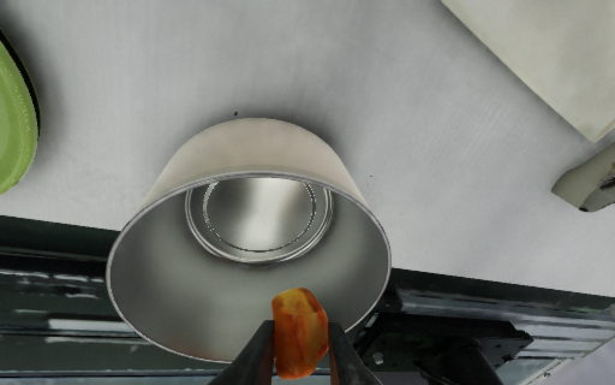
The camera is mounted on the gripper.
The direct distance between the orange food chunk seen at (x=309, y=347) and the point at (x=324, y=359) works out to 20 centimeters.
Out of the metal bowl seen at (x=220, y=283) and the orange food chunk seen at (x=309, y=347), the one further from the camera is the metal bowl.
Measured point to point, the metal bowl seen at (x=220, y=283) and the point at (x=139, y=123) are 10 centimeters apart.
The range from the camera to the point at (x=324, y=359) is 28 centimeters.
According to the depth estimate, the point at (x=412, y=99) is 15 centimeters from the camera.
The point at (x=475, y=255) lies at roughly 23 centimeters from the camera.
